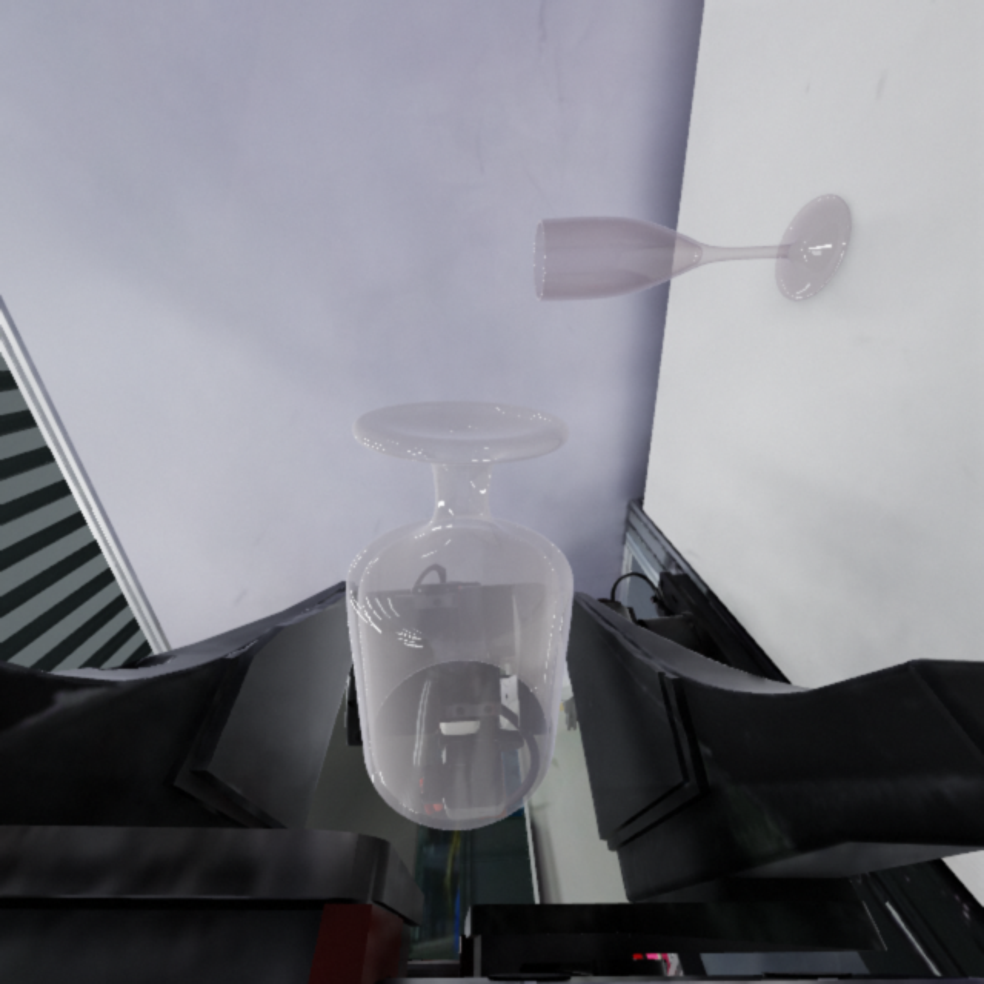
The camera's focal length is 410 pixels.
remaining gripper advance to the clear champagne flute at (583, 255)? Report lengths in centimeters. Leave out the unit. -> 23.8
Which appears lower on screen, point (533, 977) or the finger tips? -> point (533, 977)
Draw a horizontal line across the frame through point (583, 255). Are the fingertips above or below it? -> below
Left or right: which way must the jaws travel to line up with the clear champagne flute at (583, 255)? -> right
